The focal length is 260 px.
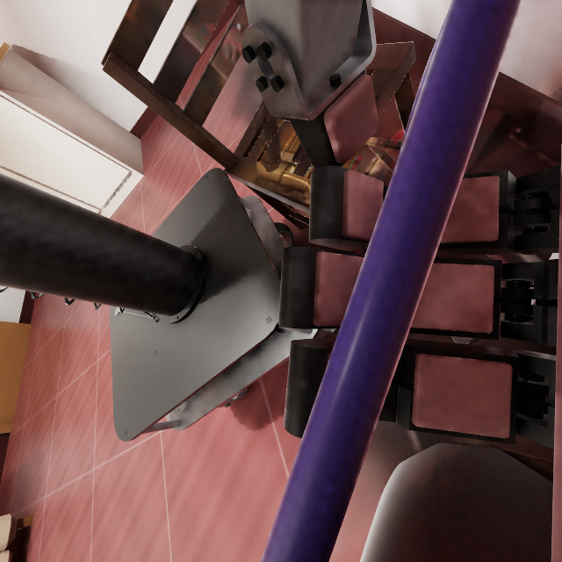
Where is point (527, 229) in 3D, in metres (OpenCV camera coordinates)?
(0.092, -0.019, 0.098)

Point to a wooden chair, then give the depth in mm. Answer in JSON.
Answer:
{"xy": [277, 162], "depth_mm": 618}

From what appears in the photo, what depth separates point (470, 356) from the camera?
0.288 feet

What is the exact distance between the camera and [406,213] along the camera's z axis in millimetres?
17

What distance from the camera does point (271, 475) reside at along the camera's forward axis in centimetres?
80.6

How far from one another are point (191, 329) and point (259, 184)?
37.1 cm

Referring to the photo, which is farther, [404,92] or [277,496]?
[277,496]

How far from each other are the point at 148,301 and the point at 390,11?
1197 millimetres

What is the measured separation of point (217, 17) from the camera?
0.56m

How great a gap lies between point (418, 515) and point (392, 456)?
11.80 inches

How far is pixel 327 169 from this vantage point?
0.09 metres

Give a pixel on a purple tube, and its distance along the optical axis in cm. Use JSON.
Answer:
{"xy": [431, 126], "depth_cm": 1.8}

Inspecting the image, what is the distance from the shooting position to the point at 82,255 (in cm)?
43.3

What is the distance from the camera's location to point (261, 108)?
698mm

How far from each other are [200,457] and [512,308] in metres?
1.17

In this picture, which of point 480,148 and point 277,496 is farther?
point 277,496

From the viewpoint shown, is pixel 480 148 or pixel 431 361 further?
pixel 480 148

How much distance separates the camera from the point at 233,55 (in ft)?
1.98

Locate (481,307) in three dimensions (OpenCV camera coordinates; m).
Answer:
(0.069, 0.009, 0.090)
